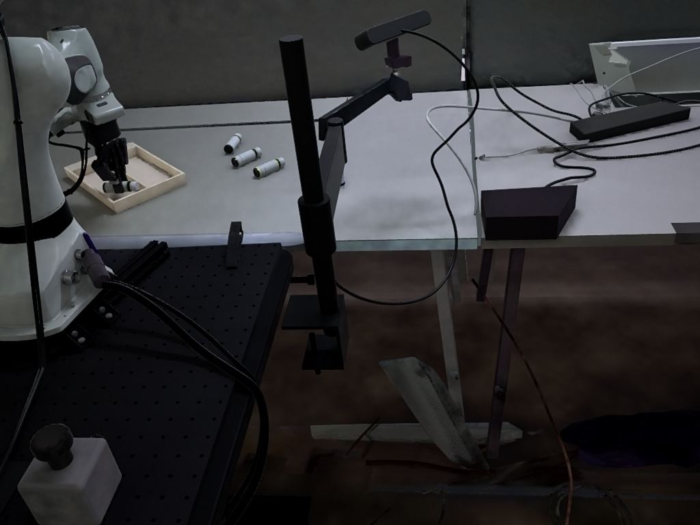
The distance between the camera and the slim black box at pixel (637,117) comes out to 1.52 m.
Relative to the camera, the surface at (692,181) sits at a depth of 1.31 m.
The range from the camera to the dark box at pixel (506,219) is 1.18 m.
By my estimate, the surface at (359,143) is 1.62 m from the camera.
